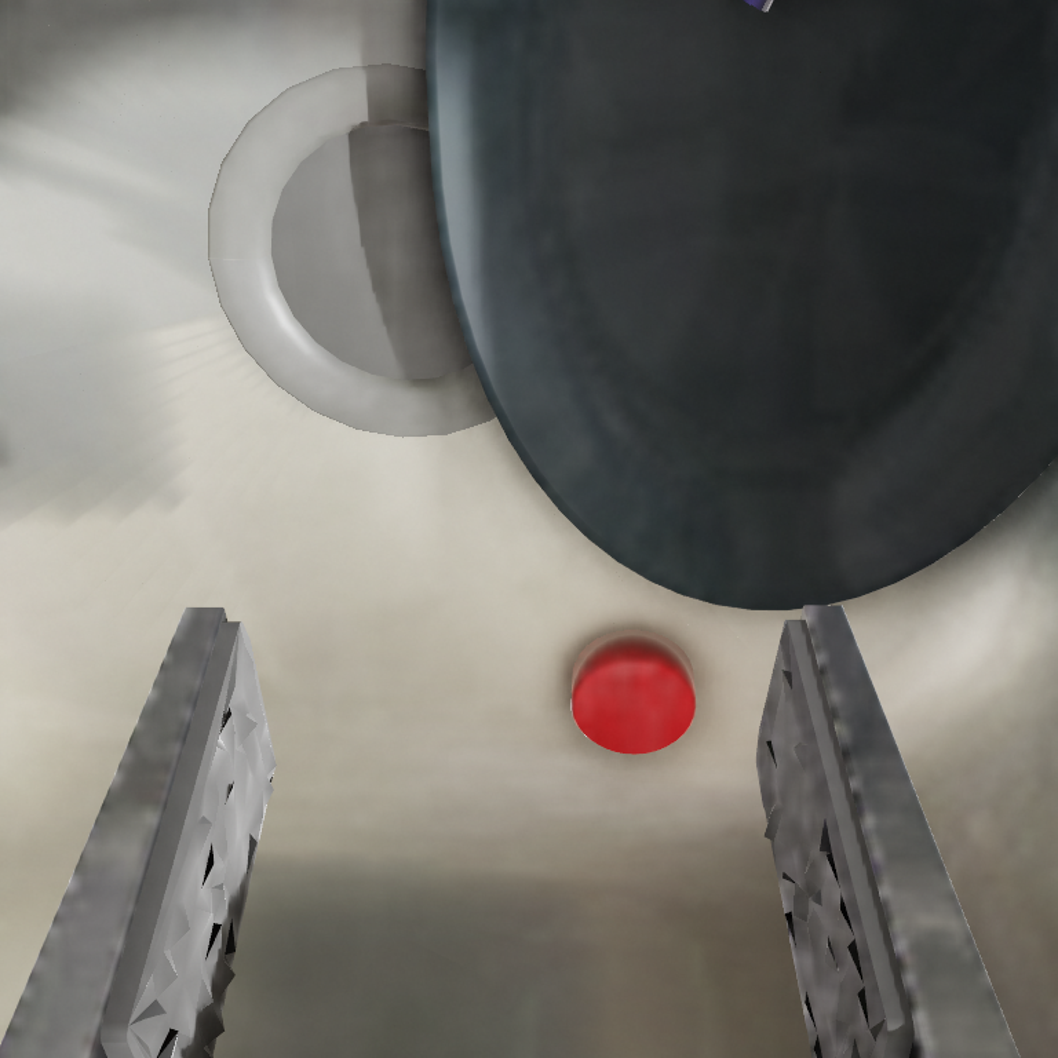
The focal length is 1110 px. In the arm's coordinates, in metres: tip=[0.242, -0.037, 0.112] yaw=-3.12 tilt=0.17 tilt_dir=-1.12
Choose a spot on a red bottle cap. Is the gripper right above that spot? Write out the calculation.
Red bottle cap: pixel (623, 706)
Going straight down, the gripper lands at: (568, 263)
Offset right in the image ≈ 0.017 m
Offset up in the image ≈ -0.117 m
Image right, in the arm's axes = (cos(yaw), sin(yaw)) = (cos(-3.12), sin(-3.12)) = (-1.000, -0.022)
Image up, in the arm's axes = (-sin(yaw), cos(yaw)) = (0.022, -1.000)
Move = offset right * image right + offset up * image up = 0.017 * (-1.000, -0.022) + (-0.117) * (0.022, -1.000) = (-0.020, 0.117) m
Target = tip + move = (0.242, -0.037) + (-0.020, 0.117) = (0.222, 0.080) m
Distance to move = sqrt((-0.020)^2 + 0.117^2) = 0.119 m
Lined up (within 0.02 m)? 0.119 >= 0.02, so no
